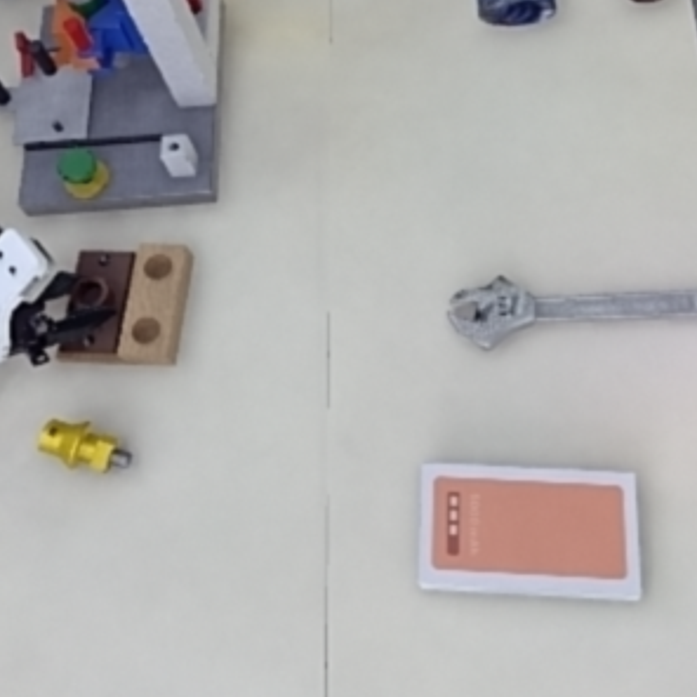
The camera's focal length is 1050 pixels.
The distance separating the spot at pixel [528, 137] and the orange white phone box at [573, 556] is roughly 42 cm.
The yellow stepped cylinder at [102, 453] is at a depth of 94 cm.
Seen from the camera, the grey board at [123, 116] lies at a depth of 108 cm.
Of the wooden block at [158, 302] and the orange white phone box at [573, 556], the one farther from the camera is the wooden block.
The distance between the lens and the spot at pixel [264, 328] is 100 cm.
